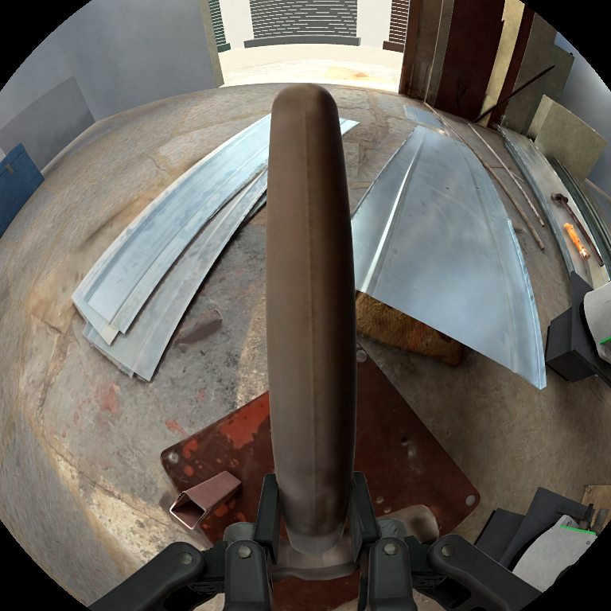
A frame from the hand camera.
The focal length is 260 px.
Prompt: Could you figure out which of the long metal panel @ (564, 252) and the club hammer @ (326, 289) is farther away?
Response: the long metal panel

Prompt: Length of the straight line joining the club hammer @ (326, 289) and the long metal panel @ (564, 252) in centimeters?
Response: approx. 96.6 cm

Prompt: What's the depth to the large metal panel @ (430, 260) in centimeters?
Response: approx. 22.9 cm

